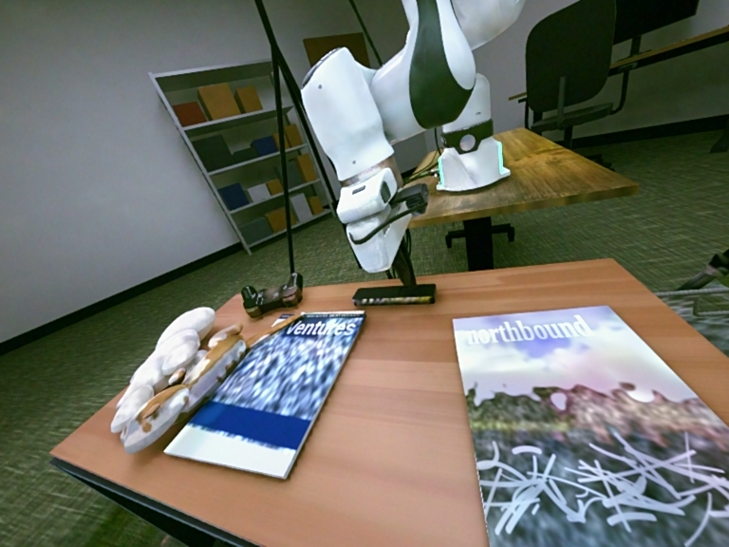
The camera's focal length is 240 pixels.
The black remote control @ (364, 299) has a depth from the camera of 0.491 meters.
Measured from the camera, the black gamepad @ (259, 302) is 0.572 meters away.
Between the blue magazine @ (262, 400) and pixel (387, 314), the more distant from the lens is pixel (387, 314).
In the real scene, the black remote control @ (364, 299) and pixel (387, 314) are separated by 0.060 meters, point to point.
